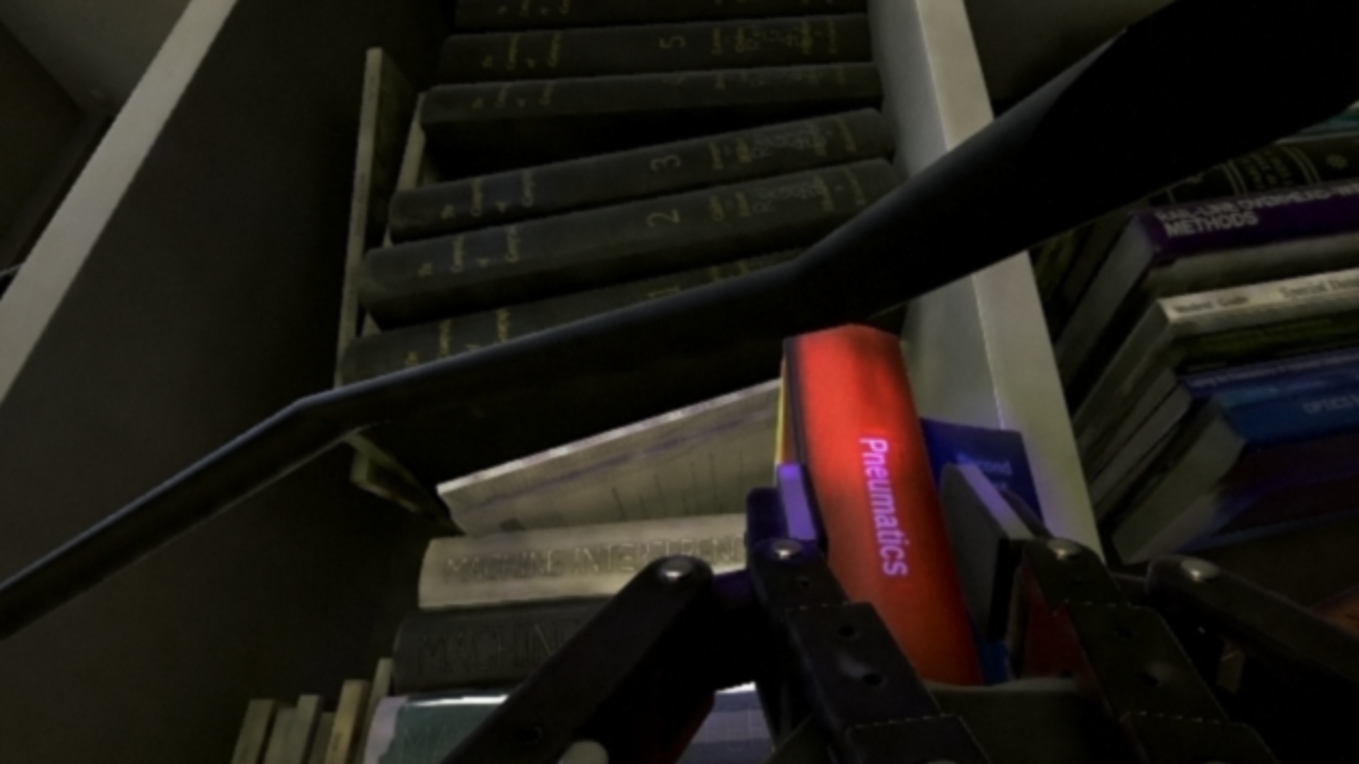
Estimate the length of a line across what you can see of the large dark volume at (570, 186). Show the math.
Actual size ≈ 28.2 cm
Edge pixels: (388, 216), (893, 134)
Size in pixels = √((893 - 388)² + (216 - 134)²) = 512 px
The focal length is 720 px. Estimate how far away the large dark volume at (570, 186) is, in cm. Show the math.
Distance from the camera = focal length · actual size / size in pixels = 720 · 28.2 / 512 = 39.7 cm
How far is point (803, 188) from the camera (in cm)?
38.4
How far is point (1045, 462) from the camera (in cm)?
23.9
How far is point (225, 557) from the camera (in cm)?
37.4
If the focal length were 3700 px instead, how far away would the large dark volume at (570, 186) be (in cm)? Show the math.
Distance from the camera = focal length · actual size / size in pixels = 3700 · 28.2 / 512 = 203.8 cm
